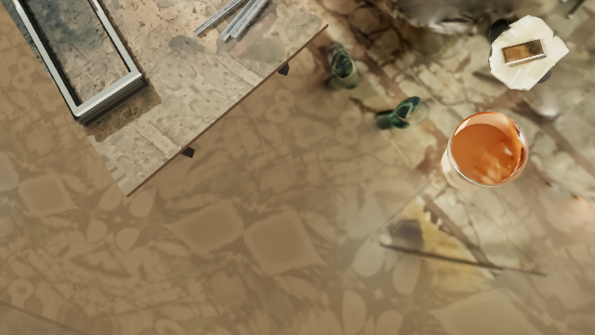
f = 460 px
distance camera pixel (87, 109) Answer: about 1.54 m
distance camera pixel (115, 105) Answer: about 1.61 m
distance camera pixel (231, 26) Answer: about 1.61 m
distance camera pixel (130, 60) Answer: about 1.54 m
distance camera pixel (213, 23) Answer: about 1.63 m
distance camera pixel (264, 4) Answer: about 1.62 m
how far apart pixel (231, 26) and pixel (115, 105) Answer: about 0.49 m
